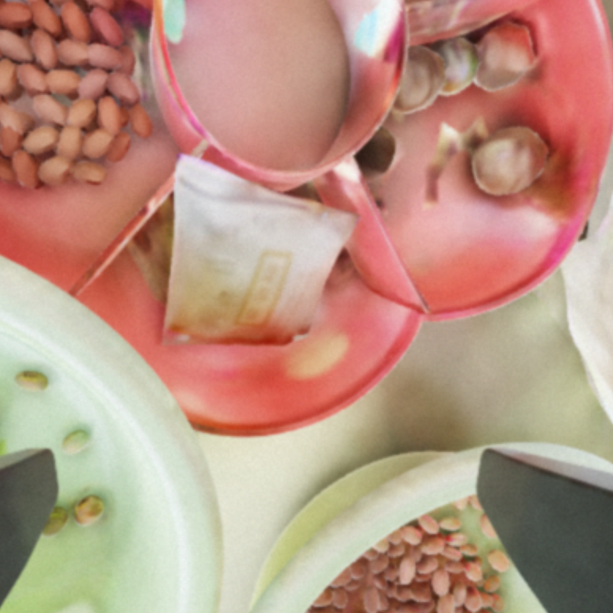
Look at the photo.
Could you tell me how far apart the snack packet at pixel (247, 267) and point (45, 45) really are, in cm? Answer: 10.9 cm.
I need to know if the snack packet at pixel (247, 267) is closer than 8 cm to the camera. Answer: Nope.
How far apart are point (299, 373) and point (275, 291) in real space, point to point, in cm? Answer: 4.3 cm.
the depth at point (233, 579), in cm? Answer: 24.2 cm.
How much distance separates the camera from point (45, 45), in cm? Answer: 16.4 cm.
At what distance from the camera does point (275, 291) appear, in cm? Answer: 19.2 cm.
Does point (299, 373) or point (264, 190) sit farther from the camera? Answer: Point (299, 373).
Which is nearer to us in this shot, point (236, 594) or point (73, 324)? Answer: Point (73, 324).
